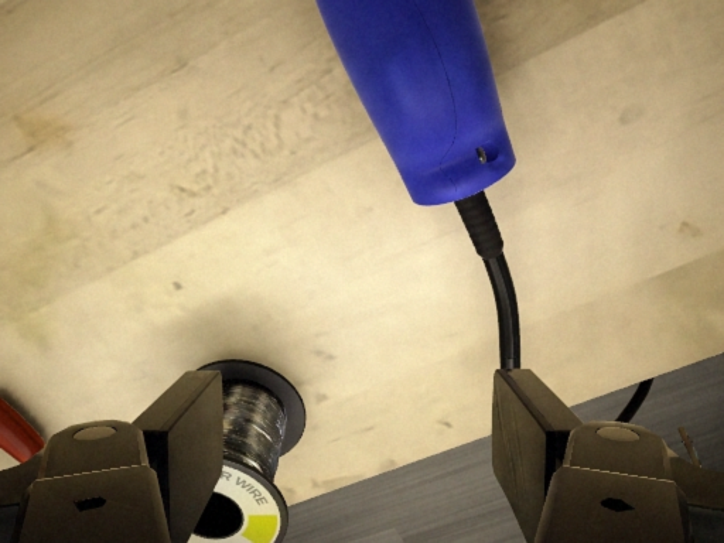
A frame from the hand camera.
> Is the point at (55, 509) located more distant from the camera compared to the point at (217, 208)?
Nope.
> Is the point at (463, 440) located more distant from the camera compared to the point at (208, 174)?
Yep.
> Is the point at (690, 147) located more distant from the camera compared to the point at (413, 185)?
Yep.
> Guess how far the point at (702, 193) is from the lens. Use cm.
About 22.2 cm.
